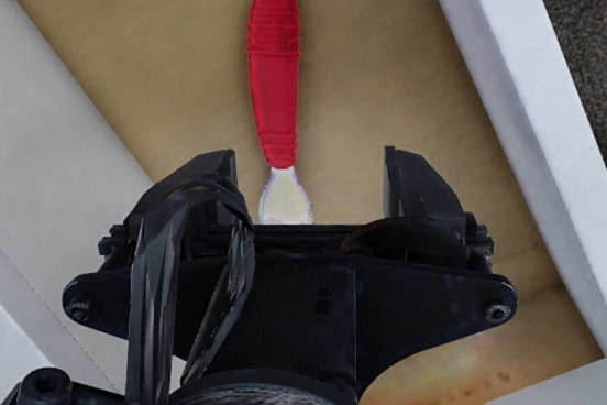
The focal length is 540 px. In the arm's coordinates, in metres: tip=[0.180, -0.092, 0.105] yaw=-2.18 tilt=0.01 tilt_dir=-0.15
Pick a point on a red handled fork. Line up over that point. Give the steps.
Red handled fork: at (273, 61)
Where the gripper would land: (321, 126)
Offset right in the image ≈ -0.017 m
Offset up in the image ≈ 0.032 m
Image right, in the arm's axes = (cos(yaw), sin(yaw)) = (cos(-2.18), sin(-2.18)) = (-0.572, -0.820)
Image up, in the arm's axes = (-sin(yaw), cos(yaw)) = (0.820, -0.572)
Move = offset right · image right + offset up · image up = -0.017 · (-0.572, -0.820) + 0.032 · (0.820, -0.572) = (0.036, -0.004) m
Target = tip + move = (0.180, -0.092) + (0.036, -0.004) = (0.216, -0.096) m
Length of the move = √(0.036² + (-0.004)²) = 0.036 m
Lined up before moving (within 0.02 m)? 0.036 ≥ 0.02, so no
